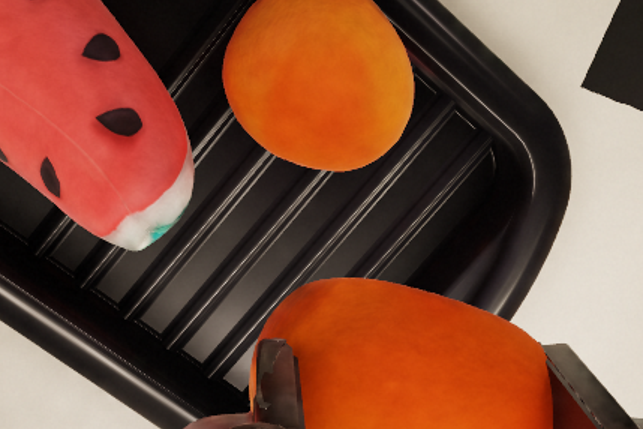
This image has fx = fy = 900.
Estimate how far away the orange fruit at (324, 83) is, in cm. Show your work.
Real span ≈ 5.2 cm
Edges: (223, 83), (413, 83)
Span in pixels = 413 − 223 = 190 px
Distance = focal length × real span ÷ span in pixels = 900 × 5.2 ÷ 190 = 24.6 cm
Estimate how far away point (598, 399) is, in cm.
14.4
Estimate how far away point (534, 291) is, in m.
0.316
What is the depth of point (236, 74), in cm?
24.5
